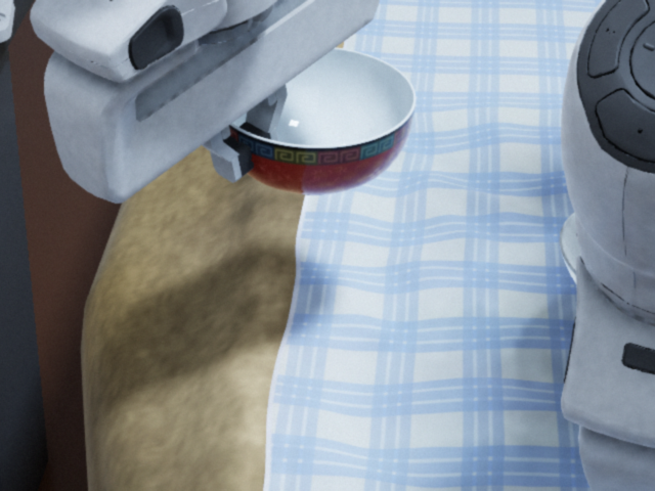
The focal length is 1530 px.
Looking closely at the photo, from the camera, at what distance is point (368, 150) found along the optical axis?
82.5cm

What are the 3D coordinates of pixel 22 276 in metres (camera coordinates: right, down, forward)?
(-0.268, 0.027, 1.338)

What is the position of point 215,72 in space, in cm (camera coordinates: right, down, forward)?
(-5.6, -8.7, 76.7)

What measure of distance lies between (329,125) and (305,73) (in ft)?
0.11

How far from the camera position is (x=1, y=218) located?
1.26 m

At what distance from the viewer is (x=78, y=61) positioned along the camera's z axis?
0.71 meters

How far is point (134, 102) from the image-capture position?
73.5 centimetres

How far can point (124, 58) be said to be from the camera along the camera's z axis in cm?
69.8

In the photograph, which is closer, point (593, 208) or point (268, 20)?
point (593, 208)

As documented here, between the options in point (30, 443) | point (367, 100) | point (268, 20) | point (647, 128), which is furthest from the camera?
point (30, 443)

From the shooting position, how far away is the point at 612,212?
1.777 feet

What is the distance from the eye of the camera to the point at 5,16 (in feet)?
3.81

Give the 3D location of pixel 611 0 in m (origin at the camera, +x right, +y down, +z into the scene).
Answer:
(0.098, -0.084, 0.526)

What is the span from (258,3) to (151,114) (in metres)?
0.08

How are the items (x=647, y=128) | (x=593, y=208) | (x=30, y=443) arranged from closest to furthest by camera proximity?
(x=647, y=128), (x=593, y=208), (x=30, y=443)

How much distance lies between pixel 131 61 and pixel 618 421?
273 mm

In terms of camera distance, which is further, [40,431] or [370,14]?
[40,431]

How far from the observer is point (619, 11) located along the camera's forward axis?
0.52m

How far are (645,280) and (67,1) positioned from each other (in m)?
0.30

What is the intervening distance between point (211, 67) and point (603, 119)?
11.68 inches

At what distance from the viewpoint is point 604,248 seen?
22.75 inches

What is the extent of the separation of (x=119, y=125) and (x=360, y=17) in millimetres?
171
